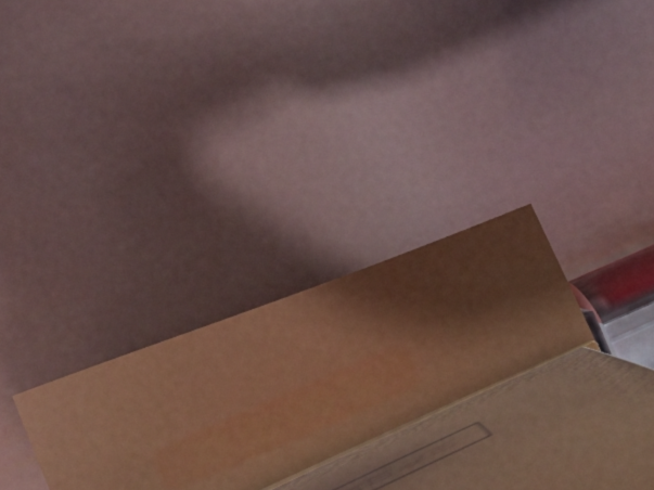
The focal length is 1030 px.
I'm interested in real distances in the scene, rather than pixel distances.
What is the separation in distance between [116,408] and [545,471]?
8.65 inches

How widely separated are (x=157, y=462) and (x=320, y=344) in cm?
9.4

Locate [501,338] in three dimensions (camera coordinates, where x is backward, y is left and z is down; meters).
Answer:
(-0.479, -0.081, 0.044)

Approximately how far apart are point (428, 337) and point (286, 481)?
0.307 feet

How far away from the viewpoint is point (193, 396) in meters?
0.475

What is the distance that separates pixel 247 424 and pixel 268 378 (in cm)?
2.3

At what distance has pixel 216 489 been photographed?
1.560 ft

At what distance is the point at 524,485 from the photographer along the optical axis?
329 mm

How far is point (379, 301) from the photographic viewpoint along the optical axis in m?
0.477

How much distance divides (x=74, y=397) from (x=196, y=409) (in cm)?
5.7

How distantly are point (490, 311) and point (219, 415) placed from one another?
13.5cm

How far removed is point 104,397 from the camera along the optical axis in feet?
1.552

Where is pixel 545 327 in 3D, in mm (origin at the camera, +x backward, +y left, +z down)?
(-479, -101, 39)

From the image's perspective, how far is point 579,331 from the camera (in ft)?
1.571

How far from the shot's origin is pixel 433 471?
1.264 ft

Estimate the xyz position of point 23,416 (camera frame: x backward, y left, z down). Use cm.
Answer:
(-47.1, 14.1, 8.0)

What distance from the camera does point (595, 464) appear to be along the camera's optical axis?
31.8 centimetres

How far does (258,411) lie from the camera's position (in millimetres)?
476
